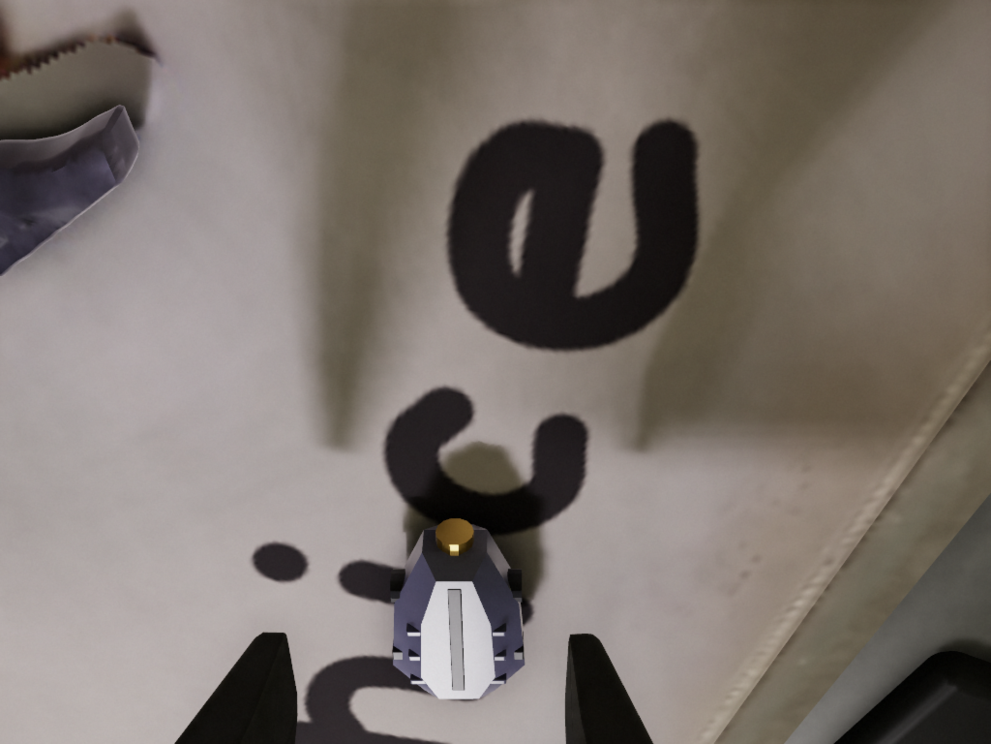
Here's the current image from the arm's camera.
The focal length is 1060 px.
For the fingers to line up with the point at [43, 401], the hand should shift 2 inches to the left.
With respect to the fingers, the point at [251, 114] is located on the left.
